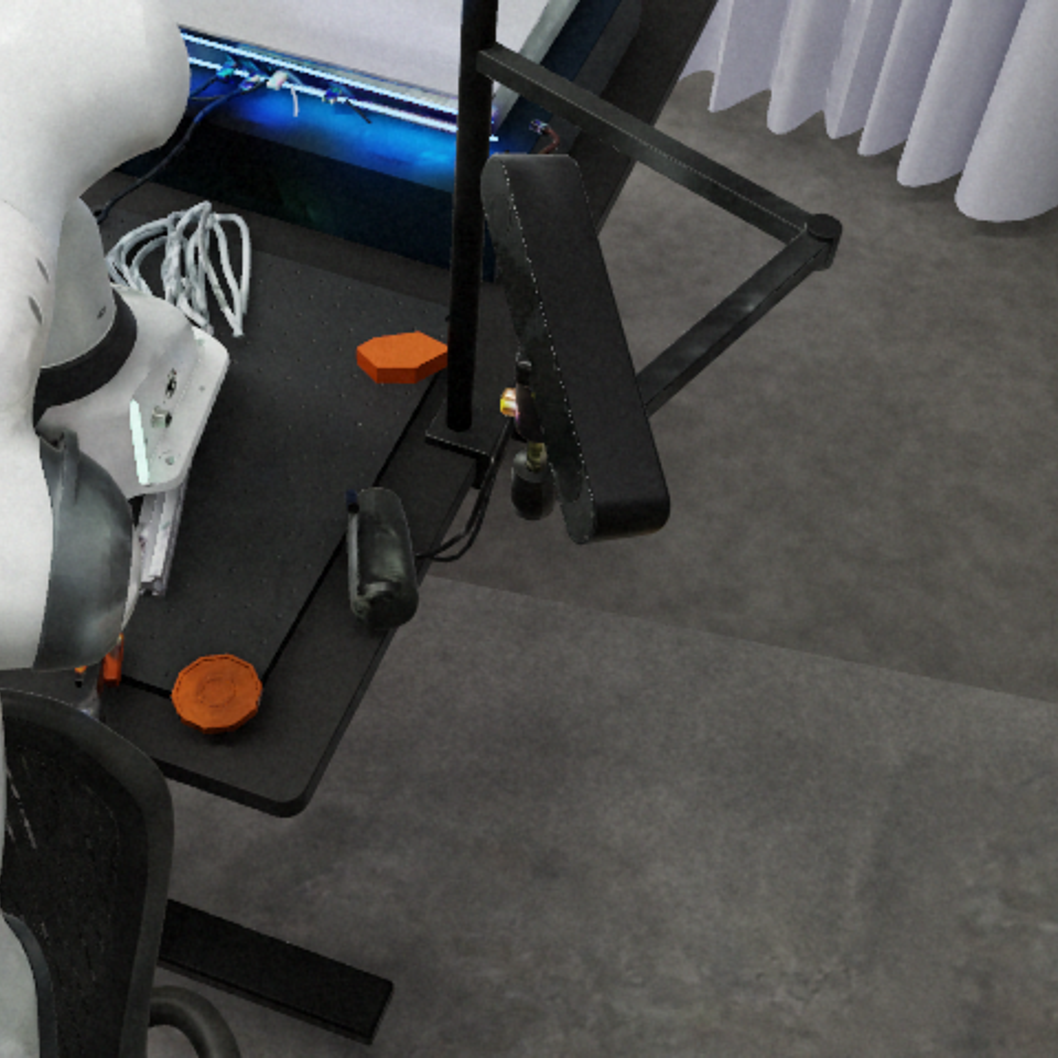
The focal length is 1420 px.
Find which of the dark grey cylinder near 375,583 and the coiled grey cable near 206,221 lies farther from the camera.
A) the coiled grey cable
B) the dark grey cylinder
A

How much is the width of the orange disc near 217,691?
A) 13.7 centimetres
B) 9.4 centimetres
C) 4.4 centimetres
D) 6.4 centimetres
D

